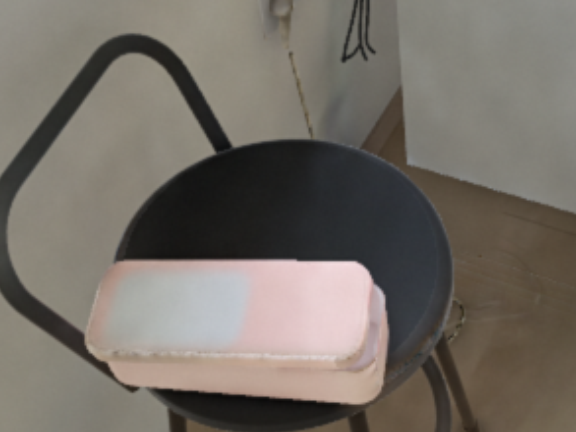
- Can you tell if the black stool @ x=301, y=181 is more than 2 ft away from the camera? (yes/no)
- yes
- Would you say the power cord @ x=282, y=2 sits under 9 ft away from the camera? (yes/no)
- yes
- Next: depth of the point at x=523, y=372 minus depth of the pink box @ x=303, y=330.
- ~2.0 ft
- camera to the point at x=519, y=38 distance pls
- ~4.2 ft
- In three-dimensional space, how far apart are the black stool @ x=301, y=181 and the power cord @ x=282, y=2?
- ~1.1 ft
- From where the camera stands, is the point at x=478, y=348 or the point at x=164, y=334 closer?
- the point at x=164, y=334
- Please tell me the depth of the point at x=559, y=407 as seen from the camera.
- ~4.2 ft
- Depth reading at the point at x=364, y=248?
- ~2.8 ft
